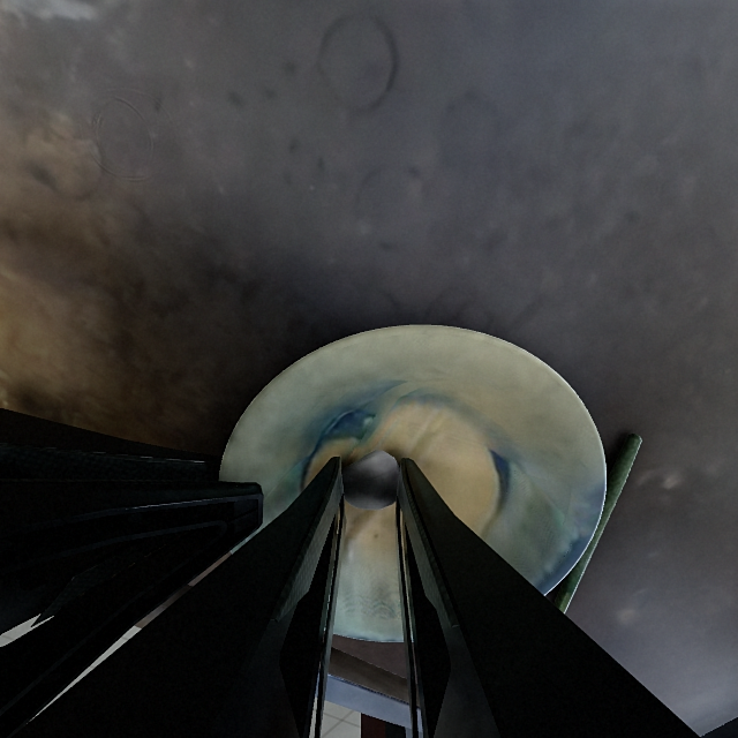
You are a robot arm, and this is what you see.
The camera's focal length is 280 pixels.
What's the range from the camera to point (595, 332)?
about 9.4 cm
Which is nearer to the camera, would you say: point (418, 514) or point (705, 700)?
point (418, 514)
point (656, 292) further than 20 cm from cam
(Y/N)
N
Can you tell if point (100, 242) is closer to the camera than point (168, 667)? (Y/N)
N
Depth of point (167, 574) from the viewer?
about 7.1 cm
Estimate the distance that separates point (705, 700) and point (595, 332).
about 24.7 cm
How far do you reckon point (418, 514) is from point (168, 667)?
about 4.6 cm
